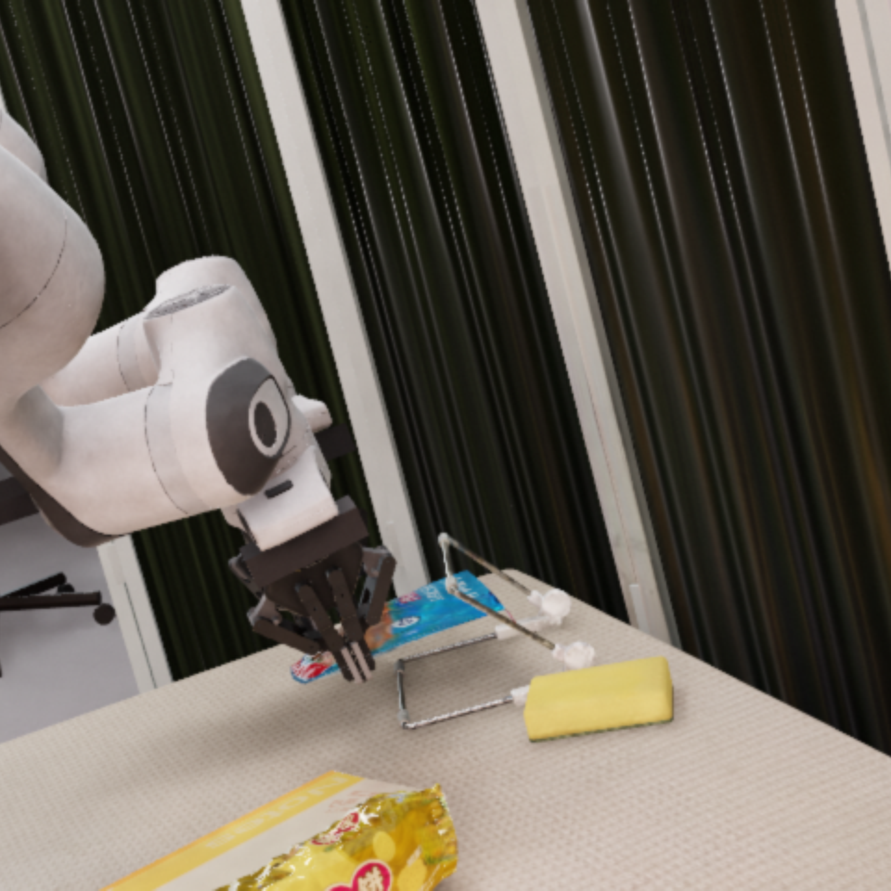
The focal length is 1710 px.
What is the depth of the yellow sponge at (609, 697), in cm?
126.0
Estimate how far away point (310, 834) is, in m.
1.186
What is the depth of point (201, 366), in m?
1.179
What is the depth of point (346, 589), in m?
1.326
